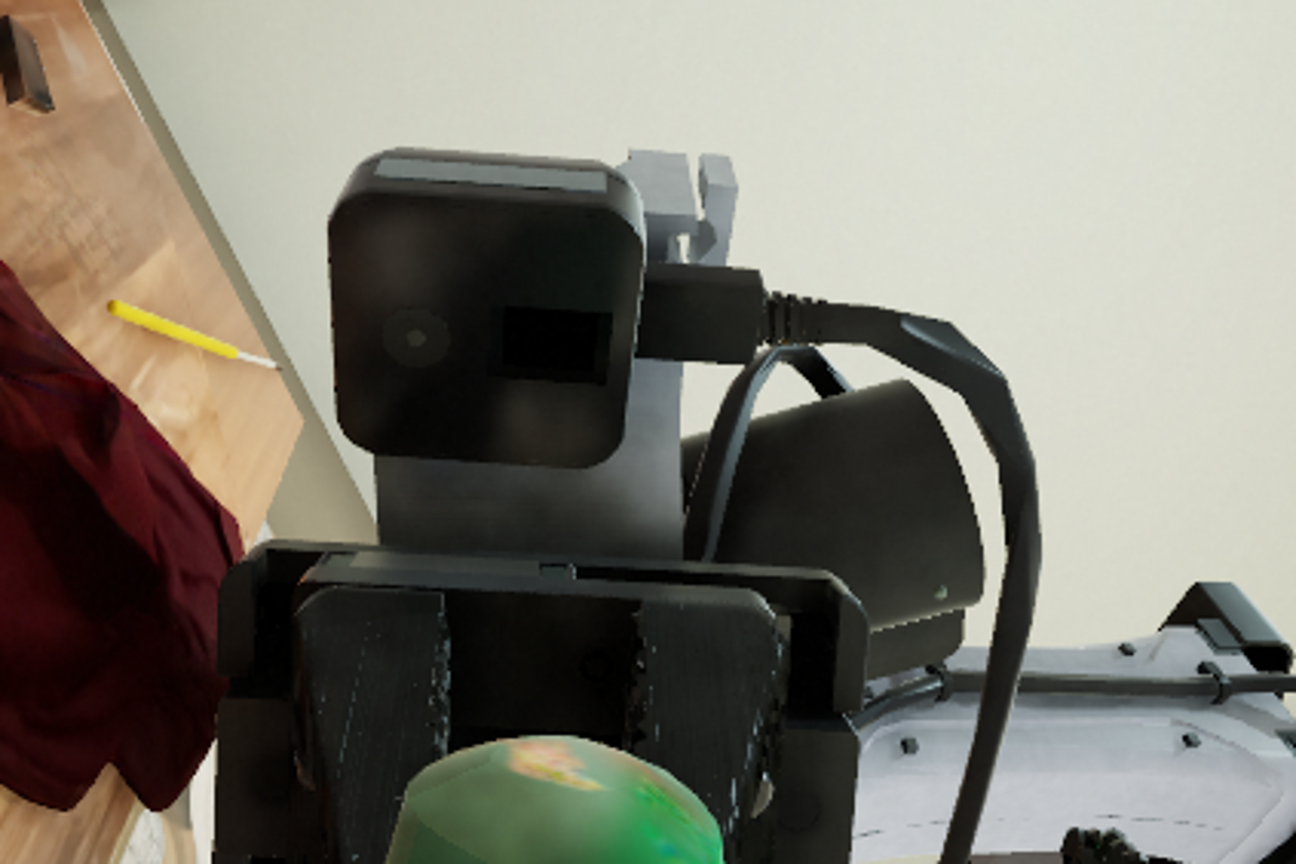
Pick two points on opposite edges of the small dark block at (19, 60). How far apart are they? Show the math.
Actual size: about 5.1 cm
Opposite edges: (8, 15), (33, 116)
Size in the image = sqrt((33 - 8)^2 + (116 - 15)^2) = 104 px
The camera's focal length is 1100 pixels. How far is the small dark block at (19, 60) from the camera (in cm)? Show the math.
Depth = focal length * actual size / size in the image = 1100 * 5.1 / 104 = 53.9 cm
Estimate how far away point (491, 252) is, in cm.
14.3
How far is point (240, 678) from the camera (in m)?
0.18
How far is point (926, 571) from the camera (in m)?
0.24
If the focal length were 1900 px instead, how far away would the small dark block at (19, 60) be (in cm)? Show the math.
Depth = focal length * actual size / size in the image = 1900 * 5.1 / 104 = 93.2 cm
